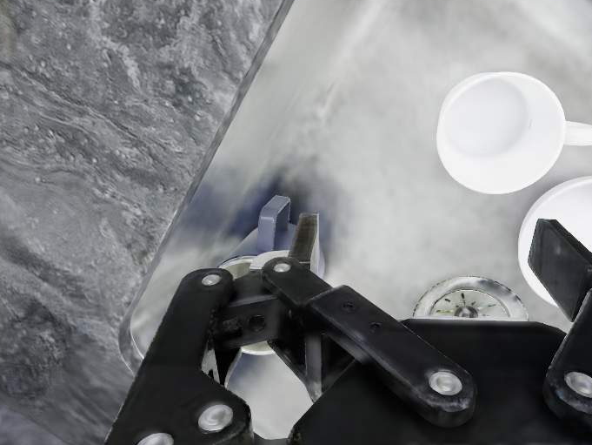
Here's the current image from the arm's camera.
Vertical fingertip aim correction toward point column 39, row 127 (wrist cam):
Up.
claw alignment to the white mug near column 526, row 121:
Right by 11.4 cm, up by 0.7 cm.
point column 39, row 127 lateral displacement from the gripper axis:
Left by 22.7 cm.
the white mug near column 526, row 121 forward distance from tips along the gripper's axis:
17.2 cm.
